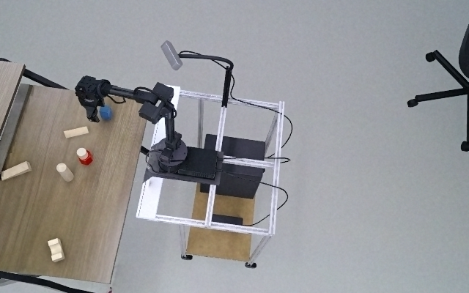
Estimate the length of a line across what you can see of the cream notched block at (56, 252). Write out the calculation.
Actual size ≈ 6.5 cm
Edges: (53, 239), (58, 260)
Apparent size = sqrt((58 - 53)^2 + (260 - 239)^2) = 22 px
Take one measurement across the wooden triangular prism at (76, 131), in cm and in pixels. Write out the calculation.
Actual size ≈ 7.6 cm
Edges: (64, 134), (87, 129)
Apparent size = sqrt((87 - 64)^2 + (134 - 129)^2) = 24 px
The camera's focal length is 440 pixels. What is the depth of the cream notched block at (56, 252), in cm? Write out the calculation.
Distance = focal length * actual size / apparent size = 440 * 6.5 / 22 = 130.0 cm
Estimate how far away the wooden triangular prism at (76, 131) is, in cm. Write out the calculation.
Distance = focal length * actual size / apparent size = 440 * 7.6 / 24 = 139.3 cm
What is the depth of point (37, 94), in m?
1.541
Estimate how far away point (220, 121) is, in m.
1.575
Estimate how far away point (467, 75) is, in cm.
209.2
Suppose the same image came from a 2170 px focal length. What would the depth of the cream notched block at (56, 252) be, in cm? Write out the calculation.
Distance = focal length * actual size / apparent size = 2170 * 6.5 / 22 = 641.1 cm
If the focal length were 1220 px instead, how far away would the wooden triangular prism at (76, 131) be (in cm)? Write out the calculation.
Distance = focal length * actual size / apparent size = 1220 * 7.6 / 24 = 386.3 cm
